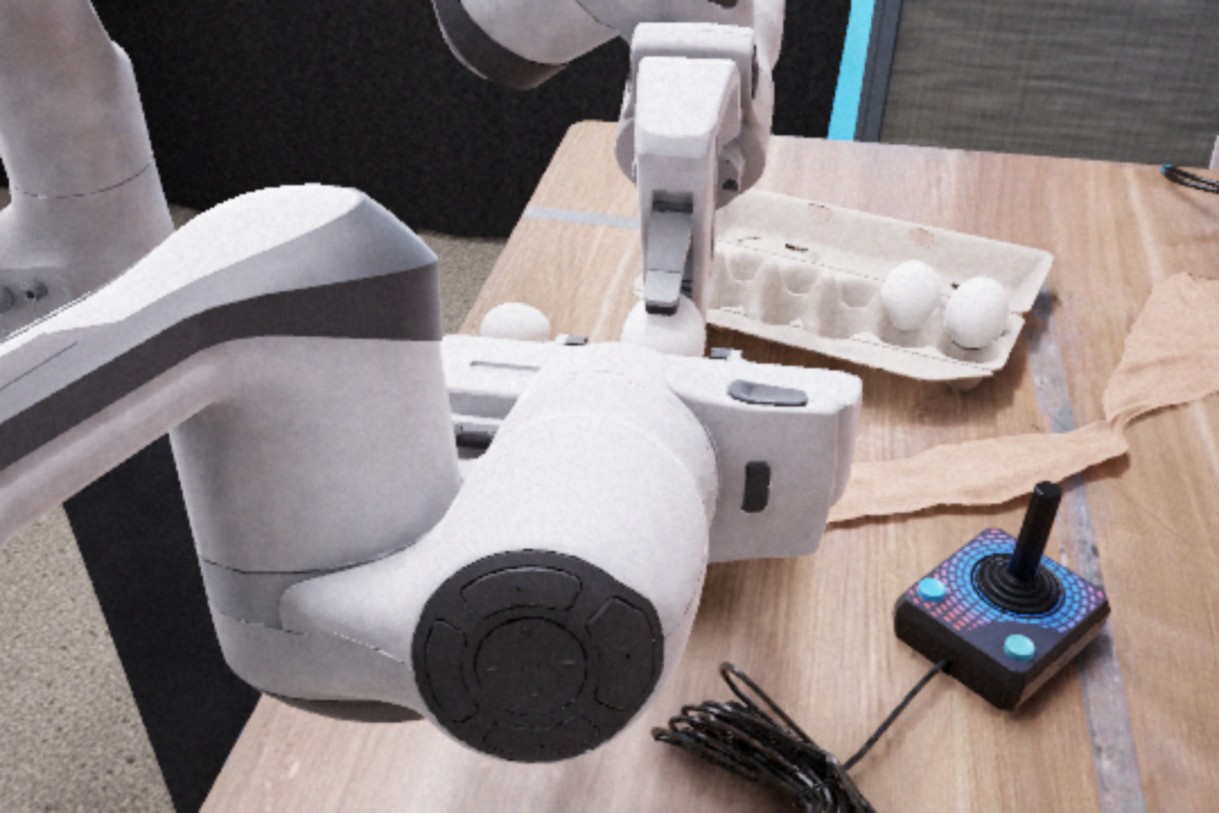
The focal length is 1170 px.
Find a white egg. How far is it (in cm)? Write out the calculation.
Pixel: (906, 310)
Endpoints: (898, 266), (925, 320)
Size in the image = sqrt((925 - 898)^2 + (320 - 266)^2) = 60 px
True size ≈ 4.6 cm
Distance = focal length * true size / size in the image = 1170 * 4.6 / 60 = 89.7 cm
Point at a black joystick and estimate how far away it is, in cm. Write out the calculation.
Pixel: (992, 635)
Endpoints: (964, 544), (1062, 666)
Size in the image = sqrt((1062 - 964)^2 + (666 - 544)^2) = 156 px
True size ≈ 8.8 cm
Distance = focal length * true size / size in the image = 1170 * 8.8 / 156 = 66.0 cm
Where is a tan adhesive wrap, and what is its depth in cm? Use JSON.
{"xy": [1188, 339], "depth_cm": 91.5}
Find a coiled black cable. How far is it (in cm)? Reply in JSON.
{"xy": [804, 762], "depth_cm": 61.6}
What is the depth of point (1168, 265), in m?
1.011
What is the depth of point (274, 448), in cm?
36.0
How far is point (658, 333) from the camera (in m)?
0.606
